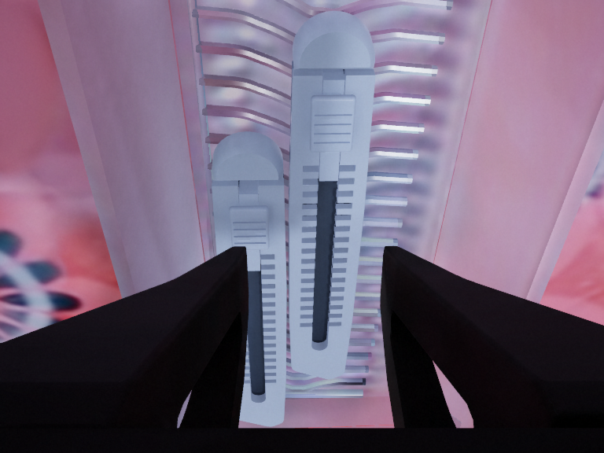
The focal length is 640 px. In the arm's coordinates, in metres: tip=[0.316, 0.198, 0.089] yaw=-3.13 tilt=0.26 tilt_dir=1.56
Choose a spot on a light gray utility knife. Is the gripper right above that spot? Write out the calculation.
Light gray utility knife: at (325, 197)
Going straight down, the gripper lands at: (313, 115)
Offset right in the image ≈ 0.005 m
Offset up in the image ≈ -0.036 m
Image right, in the arm's axes = (cos(yaw), sin(yaw)) = (cos(-3.13), sin(-3.13)) = (-1.000, -0.012)
Image up, in the arm's axes = (-sin(yaw), cos(yaw)) = (0.012, -1.000)
Move = offset right × image right + offset up × image up = 0.005 × (-1.000, -0.012) + (-0.036) × (0.012, -1.000) = (-0.005, 0.036) m
Target = tip + move = (0.316, 0.198) + (-0.005, 0.036) = (0.311, 0.234) m
Distance to move = √((-0.005)² + 0.036²) = 0.036 m
Lined up (within 0.02 m)? 0.036 ≥ 0.02, so no
